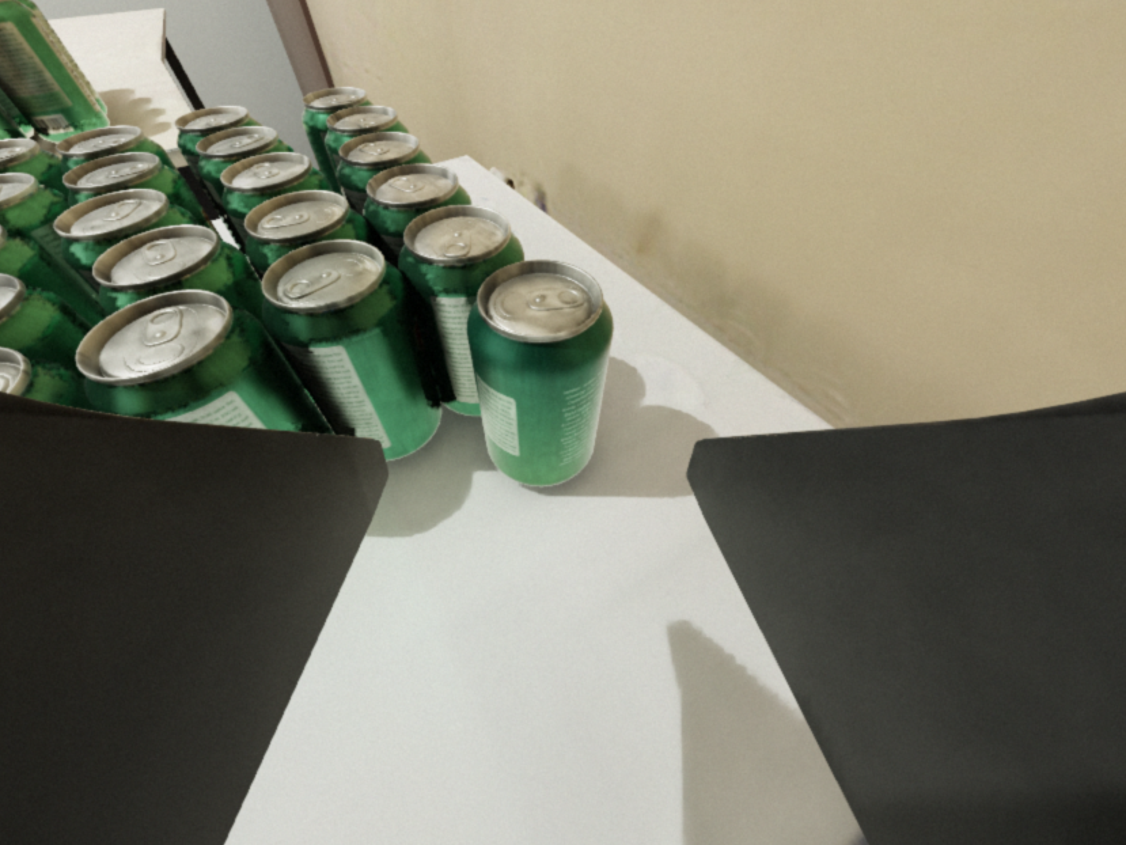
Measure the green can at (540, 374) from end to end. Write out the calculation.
True size ≈ 12.0 cm
Edge pixels: (540, 259), (540, 486)
Size in the image = 486 - 259 = 227 px
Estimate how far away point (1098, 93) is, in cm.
17.4
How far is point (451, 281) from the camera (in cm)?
19.9
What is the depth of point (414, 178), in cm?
25.9
